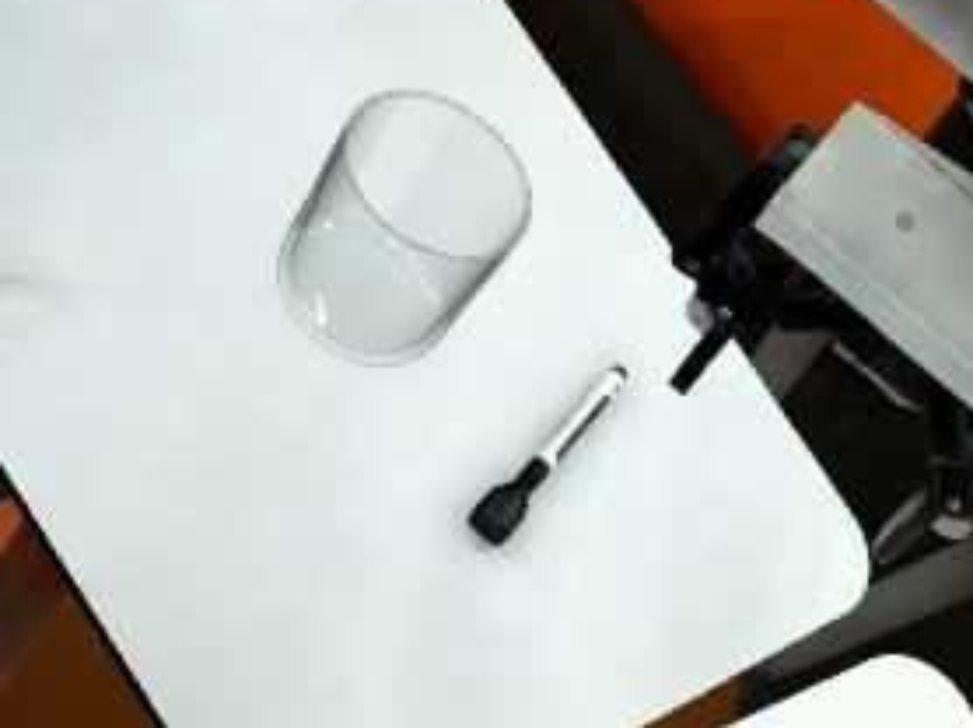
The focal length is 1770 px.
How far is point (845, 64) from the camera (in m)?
1.321
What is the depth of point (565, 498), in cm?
78.1
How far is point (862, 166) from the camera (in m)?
0.442
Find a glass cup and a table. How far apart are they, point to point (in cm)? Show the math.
Glass cup: at (372, 246), depth ≈ 68.8 cm
Table: at (271, 568), depth ≈ 68.9 cm
Gap in the image plane ≈ 13.2 cm
Depth gap = 68.9 − 68.8 = 0.1 cm
Straight-line distance = √(gap in the image plane² + depth gap²) = √(13.2² + 0.1²) = 13.2 cm
